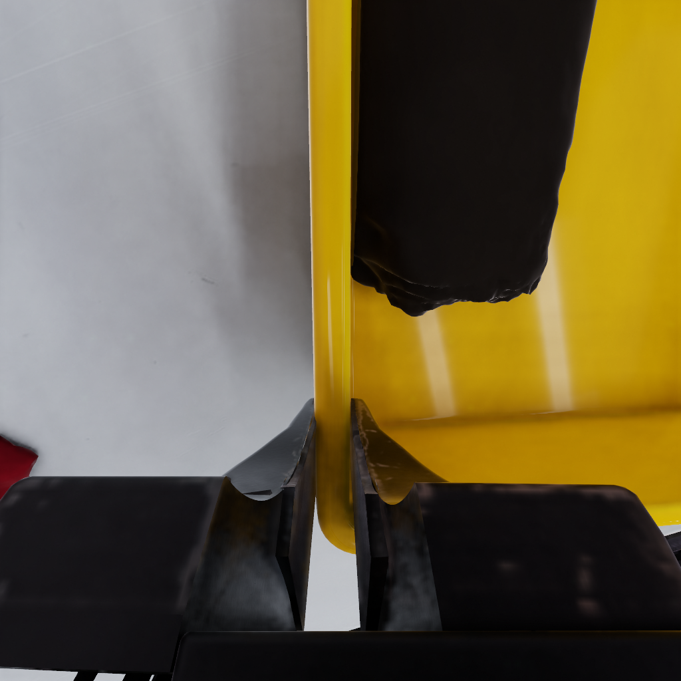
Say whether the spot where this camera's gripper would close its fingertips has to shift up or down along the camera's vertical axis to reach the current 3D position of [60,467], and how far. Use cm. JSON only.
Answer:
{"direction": "down", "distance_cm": 4.7}

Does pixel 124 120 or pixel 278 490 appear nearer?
pixel 278 490

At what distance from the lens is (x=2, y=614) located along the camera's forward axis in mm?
27

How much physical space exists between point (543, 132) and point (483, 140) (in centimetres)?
2.3

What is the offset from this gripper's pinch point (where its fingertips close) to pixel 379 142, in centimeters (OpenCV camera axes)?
(1.4, -8.0, -3.2)

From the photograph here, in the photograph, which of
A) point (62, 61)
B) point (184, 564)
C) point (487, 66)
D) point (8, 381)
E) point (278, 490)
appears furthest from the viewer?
point (8, 381)

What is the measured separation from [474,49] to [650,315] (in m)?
0.167

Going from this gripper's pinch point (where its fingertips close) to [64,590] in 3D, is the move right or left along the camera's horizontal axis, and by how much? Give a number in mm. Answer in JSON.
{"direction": "left", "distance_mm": 18}

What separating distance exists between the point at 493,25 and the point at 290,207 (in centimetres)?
10.5

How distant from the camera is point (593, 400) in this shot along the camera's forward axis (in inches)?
7.87

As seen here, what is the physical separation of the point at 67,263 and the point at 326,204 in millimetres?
144

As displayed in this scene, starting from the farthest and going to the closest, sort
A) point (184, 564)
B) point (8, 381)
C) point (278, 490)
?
1. point (8, 381)
2. point (278, 490)
3. point (184, 564)

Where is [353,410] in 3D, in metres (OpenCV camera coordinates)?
(0.004, 0.024, 0.129)

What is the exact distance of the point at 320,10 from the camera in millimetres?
91

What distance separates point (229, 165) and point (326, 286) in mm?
105

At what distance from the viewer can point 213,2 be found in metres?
0.155

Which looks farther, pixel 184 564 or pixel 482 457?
pixel 482 457

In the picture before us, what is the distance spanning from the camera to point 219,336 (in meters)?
0.193

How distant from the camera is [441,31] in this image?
0.103 meters

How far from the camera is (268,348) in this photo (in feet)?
0.651

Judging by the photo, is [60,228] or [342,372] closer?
[342,372]

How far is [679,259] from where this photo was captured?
188 millimetres

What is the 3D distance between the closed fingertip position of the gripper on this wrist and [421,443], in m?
0.058

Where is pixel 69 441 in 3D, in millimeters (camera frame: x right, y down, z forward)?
(-143, 53, 198)

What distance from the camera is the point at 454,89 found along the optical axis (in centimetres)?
10.4

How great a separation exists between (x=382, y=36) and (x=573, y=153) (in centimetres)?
11.3

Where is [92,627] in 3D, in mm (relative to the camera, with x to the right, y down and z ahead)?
(-17, 20, 26)
